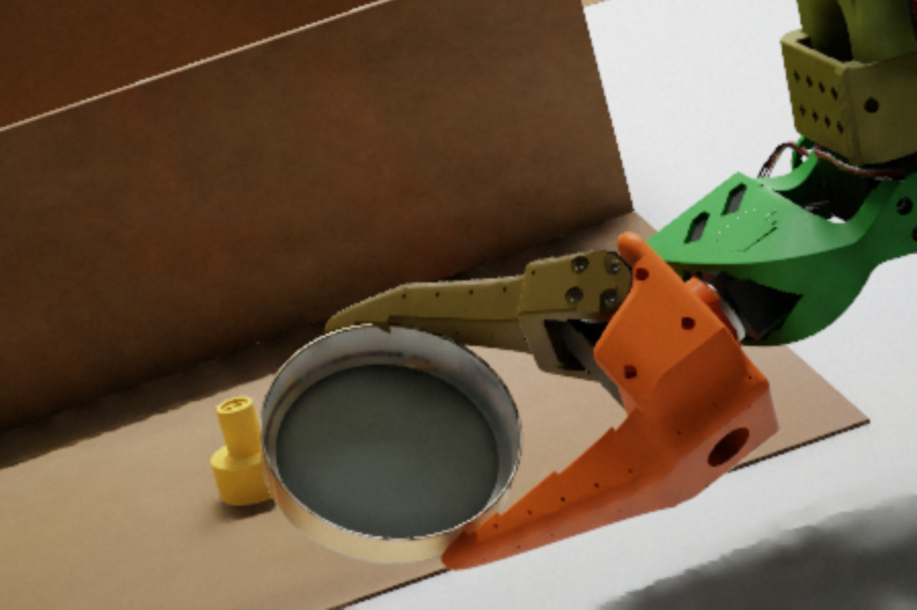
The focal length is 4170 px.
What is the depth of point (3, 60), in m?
1.621
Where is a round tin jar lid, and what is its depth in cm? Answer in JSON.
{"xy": [377, 400], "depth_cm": 119.7}
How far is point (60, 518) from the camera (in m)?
1.351
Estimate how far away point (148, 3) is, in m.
1.632
